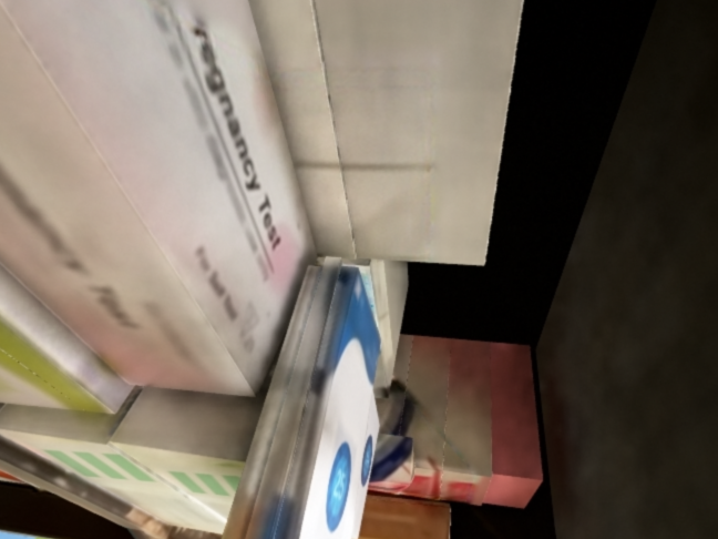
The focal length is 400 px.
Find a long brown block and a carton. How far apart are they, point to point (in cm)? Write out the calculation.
Long brown block: at (393, 528), depth ≈ 37.8 cm
Carton: at (429, 410), depth ≈ 38.7 cm
Difference across the image ≈ 11.4 cm
Depth difference = 38.7 - 37.8 = 0.9 cm
Distance = √(difference across the image² + depth difference²) = √(11.4² + 0.9²) = 11.4 cm
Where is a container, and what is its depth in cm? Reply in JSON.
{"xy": [400, 471], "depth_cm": 33.1}
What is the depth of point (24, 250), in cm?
12.1
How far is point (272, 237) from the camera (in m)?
0.18
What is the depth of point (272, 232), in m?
0.18
